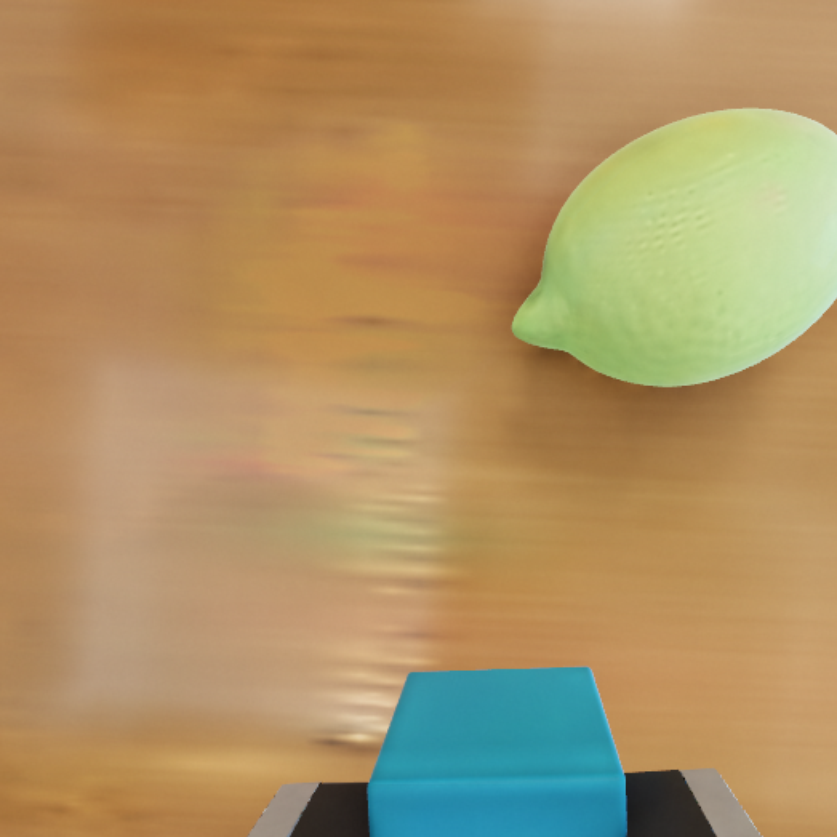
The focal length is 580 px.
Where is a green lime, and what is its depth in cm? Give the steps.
Location: (733, 285)
Opposite edges: (573, 190), (835, 300)
Span in pixels = sqrt((835 - 573)^2 + (300 - 190)^2) = 284 px
True span: about 4.7 cm
Distance from the camera = focal length * true span / span in pixels = 580 * 4.7 / 284 = 9.6 cm
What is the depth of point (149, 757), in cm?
13.9
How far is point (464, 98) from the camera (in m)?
0.129
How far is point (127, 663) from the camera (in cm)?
13.7
